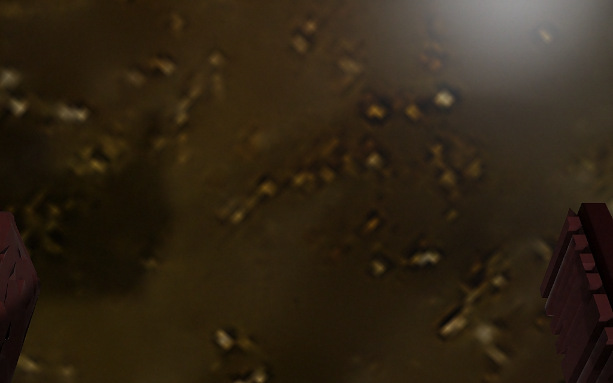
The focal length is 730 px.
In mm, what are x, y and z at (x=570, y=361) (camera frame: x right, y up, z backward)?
(44, -28, -120)

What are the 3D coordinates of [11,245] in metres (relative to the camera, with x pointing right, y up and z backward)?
(-0.049, -0.009, -0.122)

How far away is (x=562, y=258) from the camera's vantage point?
127 mm

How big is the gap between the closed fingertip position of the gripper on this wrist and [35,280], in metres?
0.047

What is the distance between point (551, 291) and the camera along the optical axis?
0.426 feet

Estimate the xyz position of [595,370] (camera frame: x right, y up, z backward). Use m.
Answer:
(0.044, -0.027, -0.111)

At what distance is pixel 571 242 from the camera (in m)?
0.120

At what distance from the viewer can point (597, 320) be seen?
10.9 centimetres

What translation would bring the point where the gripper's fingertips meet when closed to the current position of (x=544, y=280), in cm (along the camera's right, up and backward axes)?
(4.6, -0.6, -0.3)

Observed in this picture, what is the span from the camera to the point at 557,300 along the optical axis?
12.8cm

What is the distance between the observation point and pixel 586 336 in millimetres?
113

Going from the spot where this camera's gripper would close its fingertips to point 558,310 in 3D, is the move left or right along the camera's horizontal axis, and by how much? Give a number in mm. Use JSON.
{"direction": "right", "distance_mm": 46}

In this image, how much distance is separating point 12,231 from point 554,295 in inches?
3.69

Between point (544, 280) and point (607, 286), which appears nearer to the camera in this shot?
point (607, 286)

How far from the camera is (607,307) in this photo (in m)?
0.109

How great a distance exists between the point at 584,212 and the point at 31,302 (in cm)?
9.7

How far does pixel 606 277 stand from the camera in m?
0.113

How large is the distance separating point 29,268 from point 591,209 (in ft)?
0.321

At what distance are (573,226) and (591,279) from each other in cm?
1.1

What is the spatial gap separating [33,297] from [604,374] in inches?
3.81

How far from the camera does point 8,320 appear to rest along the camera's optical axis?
4.76 inches

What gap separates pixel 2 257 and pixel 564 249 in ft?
0.307
